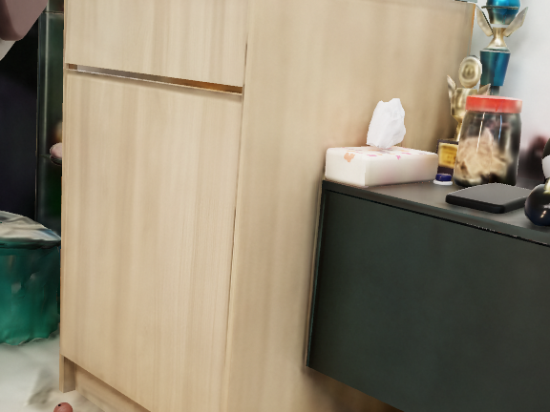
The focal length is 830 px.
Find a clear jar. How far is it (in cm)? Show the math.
Position in the image: (495, 138)
Endpoints: (459, 139), (520, 145)
Apparent span = √((520 − 459)² + (145 − 139)²) = 61 px
Physical span ≈ 10.6 cm
Depth = focal length × physical span ÷ apparent span = 830 × 10.6 ÷ 61 = 144.2 cm
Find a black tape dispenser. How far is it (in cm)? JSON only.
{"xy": [544, 210], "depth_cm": 117.7}
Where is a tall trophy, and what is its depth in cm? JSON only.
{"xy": [508, 16], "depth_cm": 159.5}
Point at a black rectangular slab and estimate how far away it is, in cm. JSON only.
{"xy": [518, 197], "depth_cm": 131.7}
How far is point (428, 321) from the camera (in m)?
1.303
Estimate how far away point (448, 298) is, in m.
1.273
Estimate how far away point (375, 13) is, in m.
1.469
